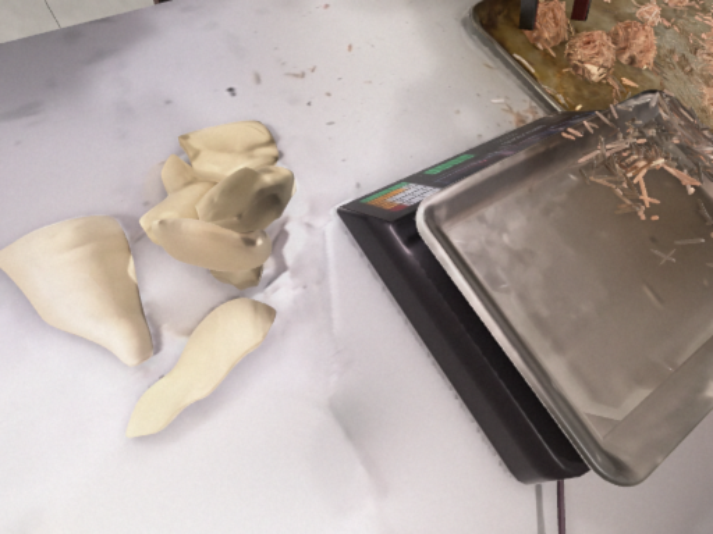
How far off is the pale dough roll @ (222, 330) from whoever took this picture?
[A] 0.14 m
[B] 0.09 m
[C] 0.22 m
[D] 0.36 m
D
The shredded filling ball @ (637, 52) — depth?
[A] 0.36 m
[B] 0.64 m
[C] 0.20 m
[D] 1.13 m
B
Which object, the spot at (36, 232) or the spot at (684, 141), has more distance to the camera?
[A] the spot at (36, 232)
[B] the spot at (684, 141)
B
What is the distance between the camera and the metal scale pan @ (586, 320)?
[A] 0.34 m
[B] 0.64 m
A
